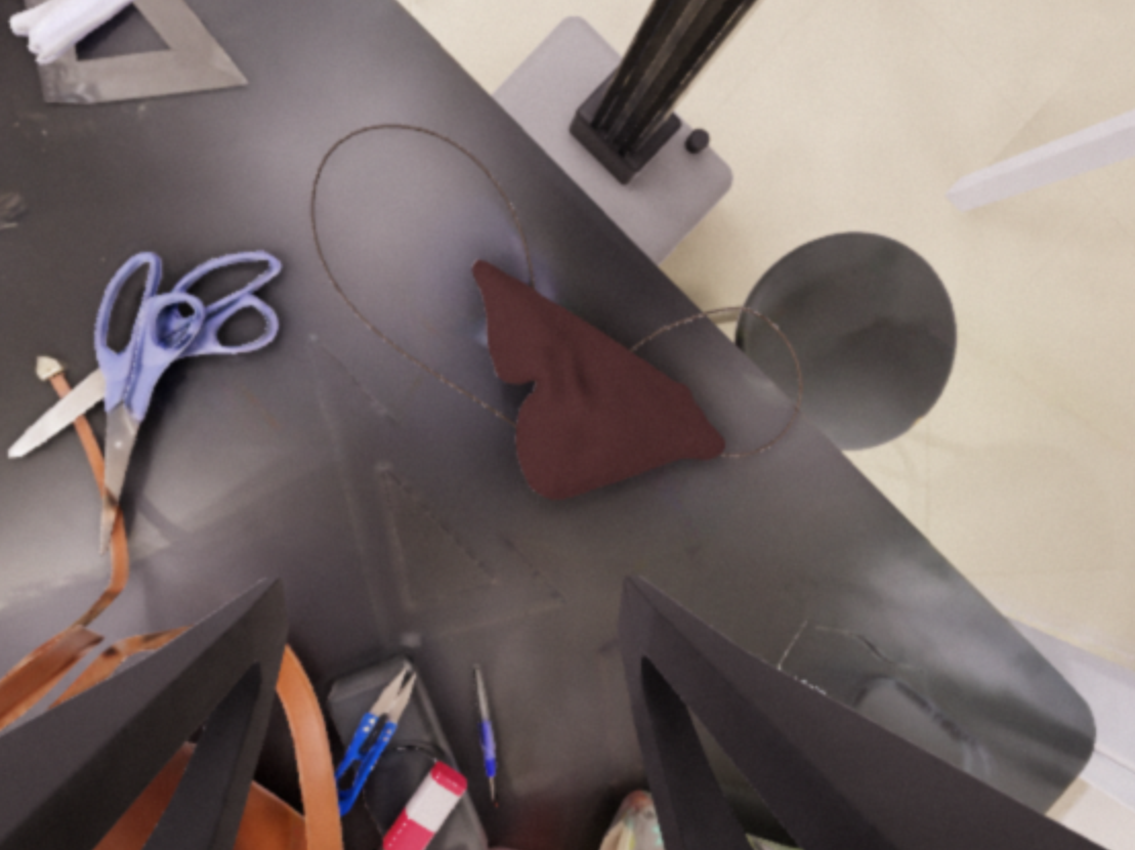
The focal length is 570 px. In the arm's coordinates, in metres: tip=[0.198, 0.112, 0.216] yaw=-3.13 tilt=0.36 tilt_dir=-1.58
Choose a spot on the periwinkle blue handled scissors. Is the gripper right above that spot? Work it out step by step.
Periwinkle blue handled scissors: at (234, 302)
Spot straight below the gripper: (455, 442)
Gap right in the image ~ -0.137 m
Gap up in the image ~ 0.087 m
Image right, in the arm's axes = (cos(yaw), sin(yaw)) = (cos(-3.13), sin(-3.13)) = (-1.000, -0.012)
Image up, in the arm's axes = (-sin(yaw), cos(yaw)) = (0.012, -1.000)
Move = gap right * image right + gap up * image up = -0.137 * (-1.000, -0.012) + 0.087 * (0.012, -1.000) = (0.138, -0.085) m
Goal = tip + move = (0.198, 0.112) + (0.138, -0.085) = (0.336, 0.027) m
Length of the move = sqrt(0.138**2 + (-0.085)**2) = 0.162 m
Lined up (within 0.02 m)? 0.162 >= 0.02, so no
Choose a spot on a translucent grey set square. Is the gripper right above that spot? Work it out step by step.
Translucent grey set square: at (197, 54)
Spot straight below the gripper: (455, 442)
Gap right in the image ~ -0.164 m
Gap up in the image ~ 0.241 m
Image right, in the arm's axes = (cos(yaw), sin(yaw)) = (cos(-3.13), sin(-3.13)) = (-1.000, -0.012)
Image up, in the arm's axes = (-sin(yaw), cos(yaw)) = (0.012, -1.000)
Move = gap right * image right + gap up * image up = -0.164 * (-1.000, -0.012) + 0.241 * (0.012, -1.000) = (0.167, -0.239) m
Goal = tip + move = (0.198, 0.112) + (0.167, -0.239) = (0.365, -0.127) m
Length of the move = sqrt(0.167**2 + (-0.239)**2) = 0.292 m
Lined up (within 0.02 m)? 0.292 >= 0.02, so no
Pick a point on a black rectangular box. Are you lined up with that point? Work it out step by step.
Black rectangular box: at (351, 705)
Spot straight below the gripper: (455, 442)
Gap right in the image ~ -0.060 m
Gap up in the image ~ -0.158 m
Image right, in the arm's axes = (cos(yaw), sin(yaw)) = (cos(-3.13), sin(-3.13)) = (-1.000, -0.012)
Image up, in the arm's axes = (-sin(yaw), cos(yaw)) = (0.012, -1.000)
Move = gap right * image right + gap up * image up = -0.060 * (-1.000, -0.012) + (-0.158) * (0.012, -1.000) = (0.058, 0.159) m
Goal = tip + move = (0.198, 0.112) + (0.058, 0.159) = (0.256, 0.271) m
Length of the move = sqrt(0.058**2 + 0.159**2) = 0.169 m
Lined up (within 0.02 m)? 0.169 >= 0.02, so no
